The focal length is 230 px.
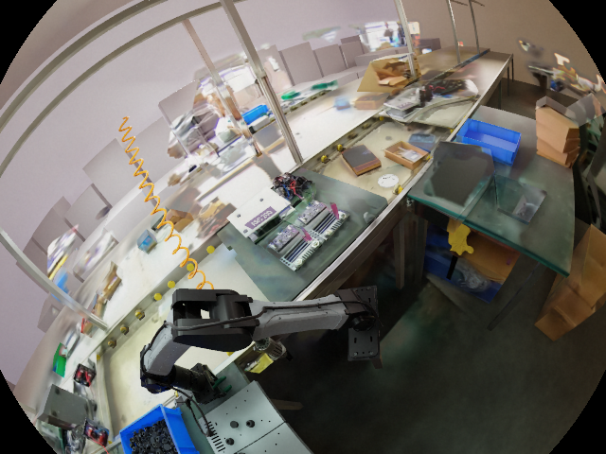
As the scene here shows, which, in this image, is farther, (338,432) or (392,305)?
(392,305)

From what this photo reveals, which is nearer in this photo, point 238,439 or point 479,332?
point 238,439

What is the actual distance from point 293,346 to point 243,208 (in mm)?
899

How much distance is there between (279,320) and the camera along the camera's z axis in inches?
14.41

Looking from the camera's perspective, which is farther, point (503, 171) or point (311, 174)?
point (311, 174)

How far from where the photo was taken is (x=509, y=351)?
767 mm

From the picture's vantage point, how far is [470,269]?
1.003 meters

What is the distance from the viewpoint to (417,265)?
116.5cm

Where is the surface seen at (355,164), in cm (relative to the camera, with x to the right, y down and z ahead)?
(27.4, -32.8, 115.2)

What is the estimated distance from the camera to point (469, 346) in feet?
2.991

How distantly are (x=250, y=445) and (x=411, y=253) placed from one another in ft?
4.744

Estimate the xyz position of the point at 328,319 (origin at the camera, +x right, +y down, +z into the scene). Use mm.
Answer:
(48, 177, 417)

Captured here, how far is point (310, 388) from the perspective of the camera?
42.81 inches

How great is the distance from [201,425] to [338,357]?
0.900m

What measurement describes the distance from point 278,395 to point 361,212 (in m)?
1.137

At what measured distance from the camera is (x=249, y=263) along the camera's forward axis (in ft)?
2.838

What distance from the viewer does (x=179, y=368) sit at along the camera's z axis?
413 millimetres

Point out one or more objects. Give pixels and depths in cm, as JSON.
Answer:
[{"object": "box", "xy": [364, 158], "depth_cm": 116.1}, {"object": "white cover", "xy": [265, 216], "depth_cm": 94.5}, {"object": "circuit board assembly", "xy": [323, 225], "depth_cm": 84.0}, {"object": "blue bin", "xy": [487, 136], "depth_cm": 89.1}]
